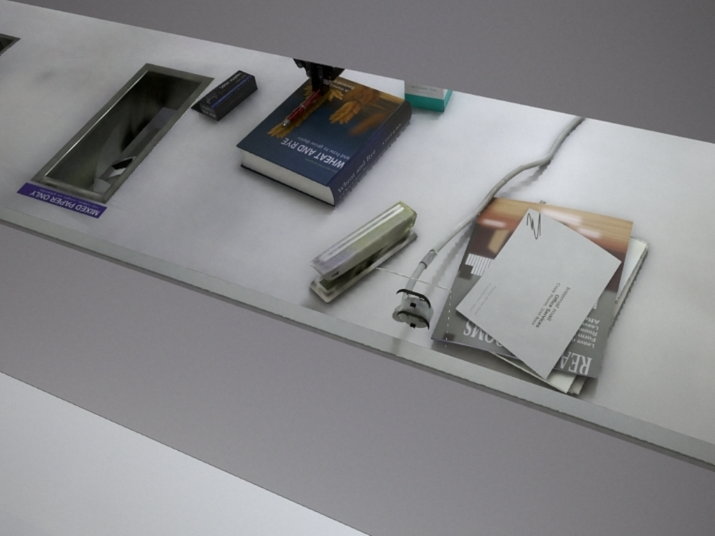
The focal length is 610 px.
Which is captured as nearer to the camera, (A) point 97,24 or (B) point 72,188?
(B) point 72,188

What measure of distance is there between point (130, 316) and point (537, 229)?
62.2 centimetres

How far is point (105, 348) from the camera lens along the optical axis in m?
1.141

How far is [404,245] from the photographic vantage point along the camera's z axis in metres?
0.899

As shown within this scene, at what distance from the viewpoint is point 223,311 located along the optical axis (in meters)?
0.771

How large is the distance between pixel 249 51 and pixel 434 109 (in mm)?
416

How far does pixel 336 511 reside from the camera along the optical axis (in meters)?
1.436

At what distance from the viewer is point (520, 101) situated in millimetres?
350

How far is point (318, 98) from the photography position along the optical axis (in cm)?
104.8

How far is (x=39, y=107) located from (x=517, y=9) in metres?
1.120

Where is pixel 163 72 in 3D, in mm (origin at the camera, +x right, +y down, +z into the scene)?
(-384, -388, 1207)

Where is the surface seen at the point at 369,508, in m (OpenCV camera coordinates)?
(0.026, 0.503, 1.274)

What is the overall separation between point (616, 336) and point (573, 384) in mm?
101

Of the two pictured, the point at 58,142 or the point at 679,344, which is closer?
the point at 679,344

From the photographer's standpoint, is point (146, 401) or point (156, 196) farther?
point (146, 401)

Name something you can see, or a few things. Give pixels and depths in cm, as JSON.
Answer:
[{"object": "cable", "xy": [437, 247], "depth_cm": 81.6}, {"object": "thick book", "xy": [319, 152], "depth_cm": 97.1}, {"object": "booklet", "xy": [621, 298], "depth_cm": 81.1}, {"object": "black box", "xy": [244, 85], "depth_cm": 111.6}, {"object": "envelope", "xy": [537, 331], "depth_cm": 77.1}, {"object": "magazine", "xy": [491, 239], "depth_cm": 86.9}]

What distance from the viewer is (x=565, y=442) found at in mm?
666

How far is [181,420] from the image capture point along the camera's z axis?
135.5cm
